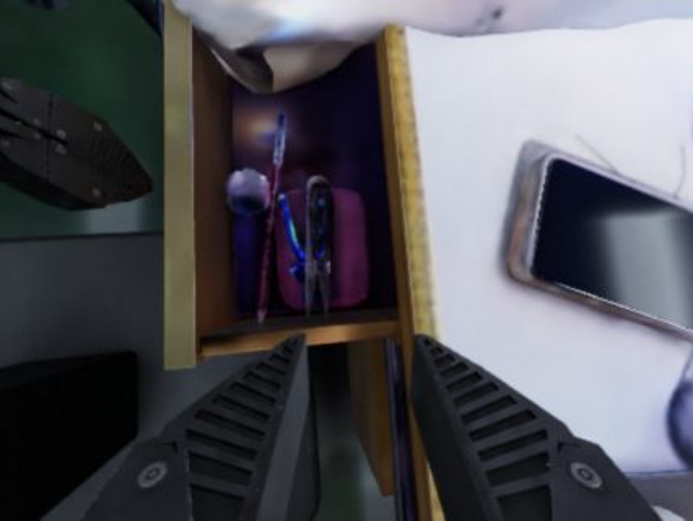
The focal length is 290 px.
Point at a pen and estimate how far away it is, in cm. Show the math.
Location: (262, 280)
Edge pixels: (260, 322), (282, 114)
Apparent span = sqrt((282 - 260)**2 + (322 - 114)**2) = 209 px
Physical span ~ 19.7 cm
Depth = focal length * physical span / apparent span = 290 * 19.7 / 209 = 27.3 cm
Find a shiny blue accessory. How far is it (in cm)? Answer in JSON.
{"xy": [295, 274], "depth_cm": 22.9}
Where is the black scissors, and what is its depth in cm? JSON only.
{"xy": [309, 293], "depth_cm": 21.6}
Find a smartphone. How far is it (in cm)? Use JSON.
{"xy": [602, 241], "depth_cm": 15.6}
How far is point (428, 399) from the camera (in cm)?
8.2
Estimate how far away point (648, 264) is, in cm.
15.9
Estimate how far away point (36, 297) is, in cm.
48.8
